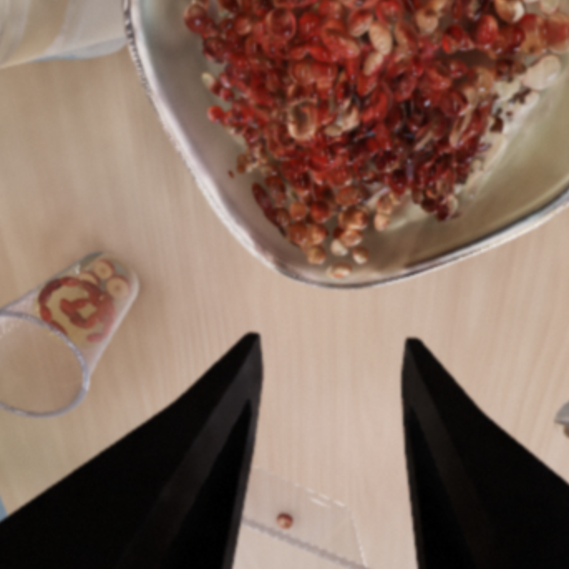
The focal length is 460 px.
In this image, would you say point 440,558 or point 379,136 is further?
point 379,136

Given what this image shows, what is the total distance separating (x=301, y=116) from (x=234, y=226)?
0.047 m

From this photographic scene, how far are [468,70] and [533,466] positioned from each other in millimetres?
125

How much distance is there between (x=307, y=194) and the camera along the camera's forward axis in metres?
0.181

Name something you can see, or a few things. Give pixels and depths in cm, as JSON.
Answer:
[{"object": "clear plastic cup", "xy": [42, 337], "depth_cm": 31.2}]

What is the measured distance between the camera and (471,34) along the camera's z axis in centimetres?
14.2

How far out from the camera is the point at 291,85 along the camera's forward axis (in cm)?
14.2

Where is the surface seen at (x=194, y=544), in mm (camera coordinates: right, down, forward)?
(-15, 47, 91)

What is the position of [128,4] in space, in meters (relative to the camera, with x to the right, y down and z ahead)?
(-0.046, -0.086, 0.139)

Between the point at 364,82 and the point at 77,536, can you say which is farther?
the point at 364,82

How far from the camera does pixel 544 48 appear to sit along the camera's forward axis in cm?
14.7

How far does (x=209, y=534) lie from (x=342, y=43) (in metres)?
0.120

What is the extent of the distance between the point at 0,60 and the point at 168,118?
0.169 feet

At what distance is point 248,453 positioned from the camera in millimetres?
102

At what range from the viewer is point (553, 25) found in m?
0.142

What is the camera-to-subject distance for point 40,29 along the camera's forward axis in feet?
0.507

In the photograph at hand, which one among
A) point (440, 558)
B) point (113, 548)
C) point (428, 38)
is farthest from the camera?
point (428, 38)

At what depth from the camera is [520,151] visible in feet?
0.575
